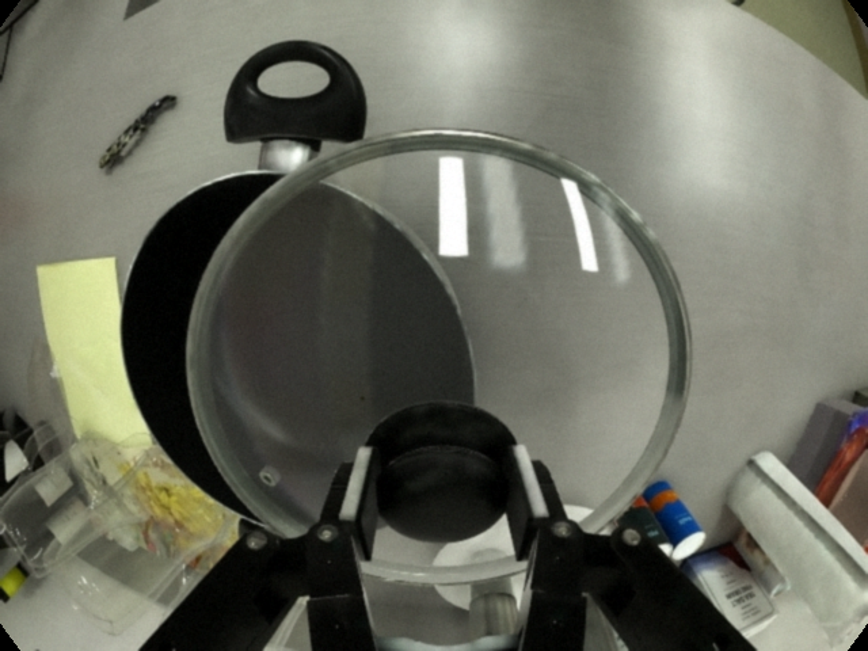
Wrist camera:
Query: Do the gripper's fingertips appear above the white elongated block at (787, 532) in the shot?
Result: Yes.
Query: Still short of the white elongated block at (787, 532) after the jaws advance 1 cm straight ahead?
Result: yes
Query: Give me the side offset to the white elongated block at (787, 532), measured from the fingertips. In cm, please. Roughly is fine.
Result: I'd say 39 cm to the right.
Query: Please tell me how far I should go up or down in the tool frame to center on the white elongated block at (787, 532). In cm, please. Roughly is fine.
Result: You need 20 cm down.
